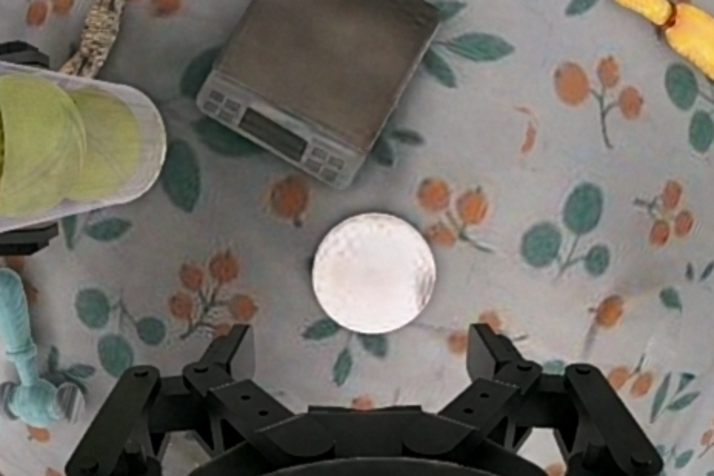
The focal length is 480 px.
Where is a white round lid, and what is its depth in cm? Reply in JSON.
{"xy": [388, 267], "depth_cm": 29.1}
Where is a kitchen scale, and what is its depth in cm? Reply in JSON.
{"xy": [286, 76], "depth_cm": 26.9}
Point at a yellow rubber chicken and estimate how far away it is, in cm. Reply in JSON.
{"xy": [710, 46], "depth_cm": 25.9}
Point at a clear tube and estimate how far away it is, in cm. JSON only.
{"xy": [57, 150], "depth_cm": 17.0}
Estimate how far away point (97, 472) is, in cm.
8.2
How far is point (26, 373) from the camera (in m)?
0.280
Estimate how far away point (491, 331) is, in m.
0.168
